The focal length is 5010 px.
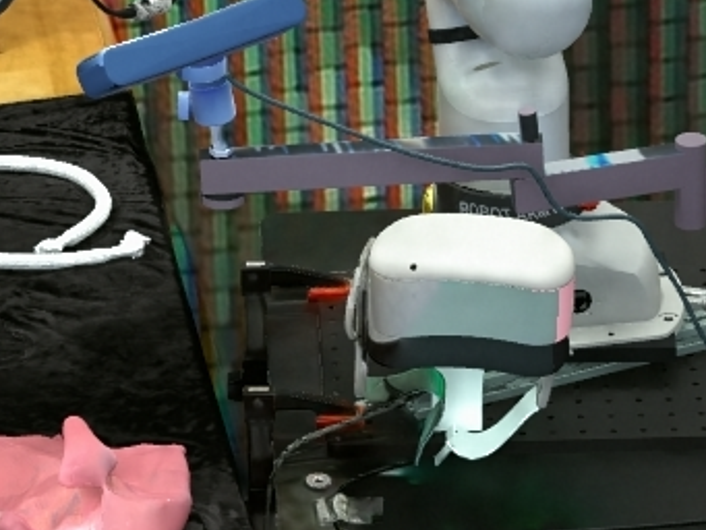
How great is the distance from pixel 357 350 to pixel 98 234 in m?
0.405

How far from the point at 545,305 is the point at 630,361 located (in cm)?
22.1

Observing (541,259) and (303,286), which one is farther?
(303,286)

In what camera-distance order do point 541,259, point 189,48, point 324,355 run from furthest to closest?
1. point 324,355
2. point 541,259
3. point 189,48

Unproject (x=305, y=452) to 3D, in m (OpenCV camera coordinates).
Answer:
(-0.040, 0.157, 4.199)

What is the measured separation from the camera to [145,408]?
4165mm

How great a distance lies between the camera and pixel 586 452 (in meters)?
4.194

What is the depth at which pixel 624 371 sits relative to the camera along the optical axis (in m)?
4.286

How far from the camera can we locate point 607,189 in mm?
3674

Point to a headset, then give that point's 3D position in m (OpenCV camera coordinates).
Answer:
(508, 284), at (0.125, 0.016, 4.033)

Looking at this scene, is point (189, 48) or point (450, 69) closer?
point (189, 48)

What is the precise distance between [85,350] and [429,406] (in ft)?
0.976

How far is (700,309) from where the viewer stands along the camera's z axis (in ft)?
14.217

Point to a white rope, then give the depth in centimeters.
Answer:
(133,249), 439.1 centimeters

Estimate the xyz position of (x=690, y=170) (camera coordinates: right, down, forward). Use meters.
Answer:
(0.247, -0.069, 3.676)

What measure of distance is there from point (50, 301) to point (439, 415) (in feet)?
1.286

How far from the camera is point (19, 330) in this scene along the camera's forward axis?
14.070ft

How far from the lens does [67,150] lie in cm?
456.8

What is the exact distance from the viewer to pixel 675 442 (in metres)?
4.189
